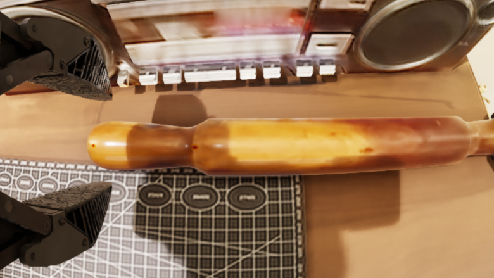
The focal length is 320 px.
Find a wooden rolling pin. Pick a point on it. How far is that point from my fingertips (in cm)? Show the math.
Where the fingertips would meet: at (107, 141), depth: about 20.0 cm
Wooden rolling pin: at (420, 133), depth: about 20.2 cm
Ahead = object depth - fingertip depth = 20.2 - 20.0 = 0.2 cm
Right of the fingertips: about 22.6 cm
Down from the fingertips: about -0.2 cm
Distance = sqrt(ahead^2 + right^2 + down^2) = sqrt(0.2^2 + 22.6^2 + (-0.2)^2) = 22.6 cm
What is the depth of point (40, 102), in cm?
27.3
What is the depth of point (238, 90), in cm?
26.8
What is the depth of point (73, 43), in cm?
13.5
